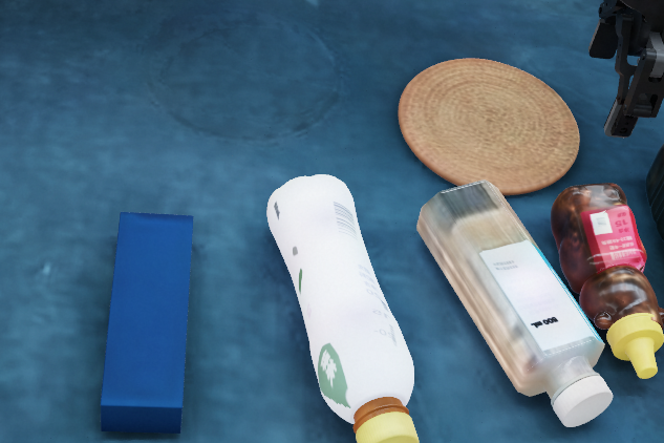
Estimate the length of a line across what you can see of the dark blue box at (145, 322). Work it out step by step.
Real span: about 5.2 cm
Edges: (108, 321), (186, 325)
Apparent span = sqrt((186 - 108)^2 + (325 - 321)^2) = 78 px
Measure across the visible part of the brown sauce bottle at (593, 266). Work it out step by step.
Real span: about 6.3 cm
Edges: (564, 277), (644, 248)
Apparent span = sqrt((644 - 564)^2 + (277 - 248)^2) = 85 px
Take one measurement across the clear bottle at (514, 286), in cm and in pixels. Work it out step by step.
Real span: about 7.0 cm
Edges: (470, 315), (550, 264)
Apparent span = sqrt((550 - 470)^2 + (315 - 264)^2) = 95 px
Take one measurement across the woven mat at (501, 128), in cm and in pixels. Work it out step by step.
Real span: about 15.4 cm
Edges: (398, 107), (578, 144)
Apparent span = sqrt((578 - 398)^2 + (144 - 107)^2) = 184 px
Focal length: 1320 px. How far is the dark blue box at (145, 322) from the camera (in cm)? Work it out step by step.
Depth = focal length * real span / apparent span = 1320 * 5.2 / 78 = 88.0 cm
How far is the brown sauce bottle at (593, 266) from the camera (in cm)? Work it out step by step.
Depth = focal length * real span / apparent span = 1320 * 6.3 / 85 = 97.8 cm
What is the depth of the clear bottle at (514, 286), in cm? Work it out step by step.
Depth = focal length * real span / apparent span = 1320 * 7.0 / 95 = 97.3 cm
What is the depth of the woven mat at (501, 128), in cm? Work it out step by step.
Depth = focal length * real span / apparent span = 1320 * 15.4 / 184 = 110.5 cm
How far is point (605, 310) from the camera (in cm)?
96.3
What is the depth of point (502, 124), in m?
1.105
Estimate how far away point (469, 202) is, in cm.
98.4
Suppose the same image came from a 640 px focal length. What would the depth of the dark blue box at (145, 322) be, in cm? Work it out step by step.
Depth = focal length * real span / apparent span = 640 * 5.2 / 78 = 42.7 cm
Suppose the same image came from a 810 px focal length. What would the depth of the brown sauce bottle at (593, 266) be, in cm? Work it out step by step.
Depth = focal length * real span / apparent span = 810 * 6.3 / 85 = 60.0 cm
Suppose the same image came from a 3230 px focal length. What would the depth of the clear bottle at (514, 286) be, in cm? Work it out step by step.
Depth = focal length * real span / apparent span = 3230 * 7.0 / 95 = 238.0 cm
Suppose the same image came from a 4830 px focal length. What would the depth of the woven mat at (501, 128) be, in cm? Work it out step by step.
Depth = focal length * real span / apparent span = 4830 * 15.4 / 184 = 404.2 cm
